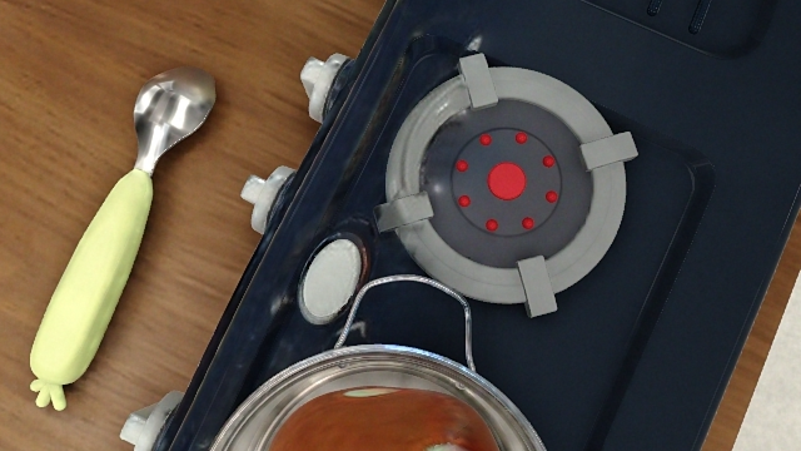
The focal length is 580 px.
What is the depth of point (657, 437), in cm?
18.6
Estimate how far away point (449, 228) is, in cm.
19.5
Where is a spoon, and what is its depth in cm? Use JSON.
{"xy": [184, 105], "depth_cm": 23.3}
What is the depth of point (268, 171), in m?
0.24
